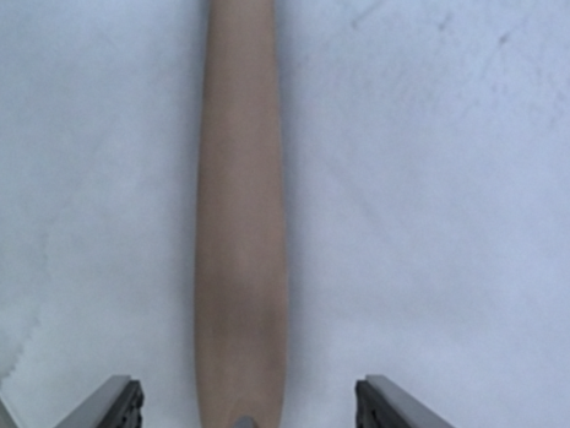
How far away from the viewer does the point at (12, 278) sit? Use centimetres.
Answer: 19.7 cm or so.
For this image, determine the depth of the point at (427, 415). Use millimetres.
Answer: I'd estimate 114 mm.
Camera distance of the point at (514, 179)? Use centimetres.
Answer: Looks like 16.4 cm.
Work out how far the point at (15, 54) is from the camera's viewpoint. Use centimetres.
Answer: Depth: 18.9 cm.
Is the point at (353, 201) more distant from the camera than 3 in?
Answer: Yep
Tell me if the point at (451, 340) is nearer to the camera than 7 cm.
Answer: Nope
